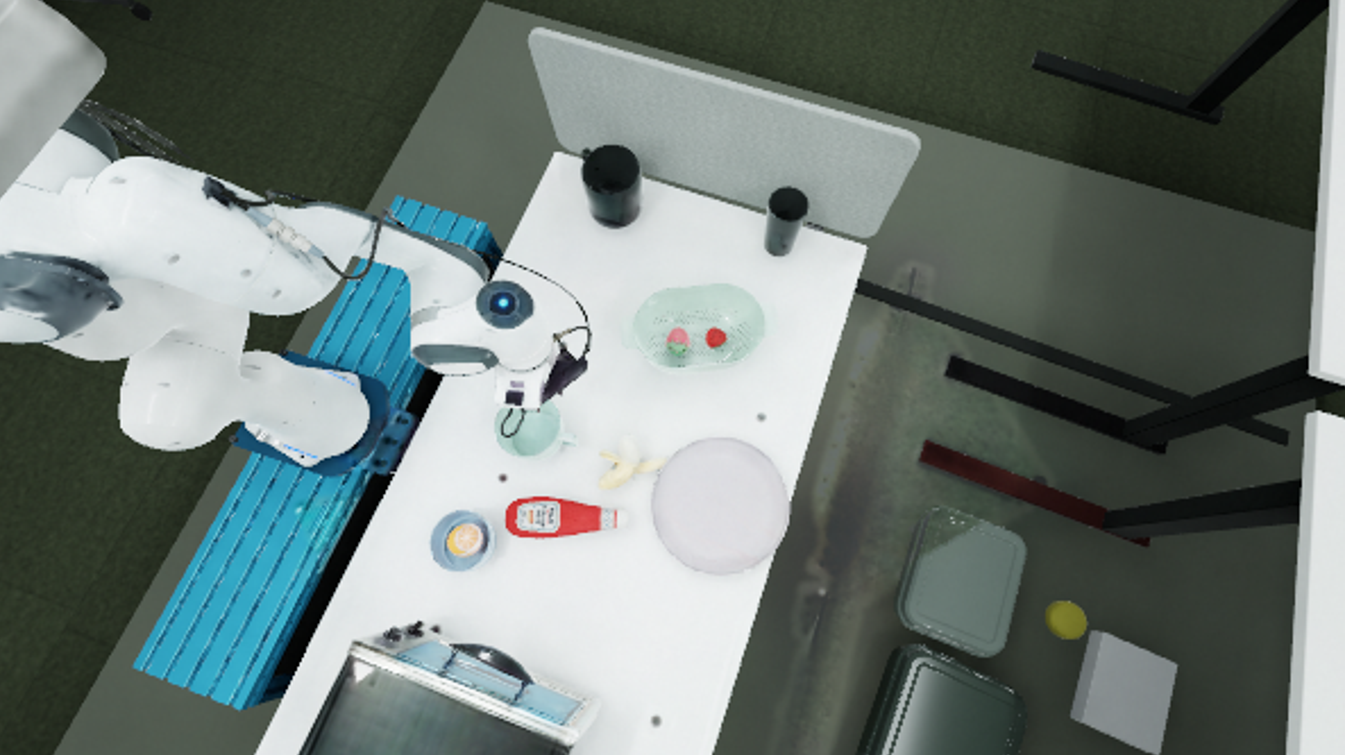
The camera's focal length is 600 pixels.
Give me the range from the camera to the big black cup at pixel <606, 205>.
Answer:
1.26 m.
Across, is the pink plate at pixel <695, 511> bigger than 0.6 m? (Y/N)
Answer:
N.
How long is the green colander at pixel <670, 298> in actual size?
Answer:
0.31 m.
